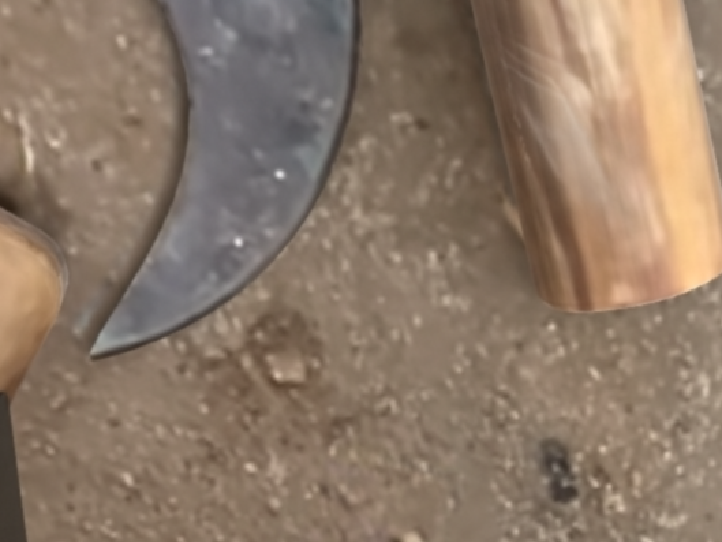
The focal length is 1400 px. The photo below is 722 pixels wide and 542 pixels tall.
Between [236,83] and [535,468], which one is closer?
[236,83]

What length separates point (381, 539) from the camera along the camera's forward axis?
0.524 metres

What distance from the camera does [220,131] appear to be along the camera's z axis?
1.588ft

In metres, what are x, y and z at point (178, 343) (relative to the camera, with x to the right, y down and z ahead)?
(-0.065, 0.026, 0.504)

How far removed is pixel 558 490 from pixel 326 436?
0.090 meters

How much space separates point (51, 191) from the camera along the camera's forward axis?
49.1 centimetres

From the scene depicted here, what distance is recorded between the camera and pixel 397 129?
1.623 feet

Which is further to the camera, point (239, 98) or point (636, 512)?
point (636, 512)

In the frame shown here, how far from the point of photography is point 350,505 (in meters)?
0.521

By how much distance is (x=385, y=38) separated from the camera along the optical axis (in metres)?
0.486

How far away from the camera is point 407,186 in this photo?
500mm

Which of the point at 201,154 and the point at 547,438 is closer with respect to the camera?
the point at 201,154

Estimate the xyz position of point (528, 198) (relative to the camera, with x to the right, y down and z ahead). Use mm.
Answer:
(53, -23, 442)

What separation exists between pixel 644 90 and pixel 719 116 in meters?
0.087

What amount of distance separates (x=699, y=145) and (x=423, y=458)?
0.160 meters

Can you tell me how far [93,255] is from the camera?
49.6 cm

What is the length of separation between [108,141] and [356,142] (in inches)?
3.37
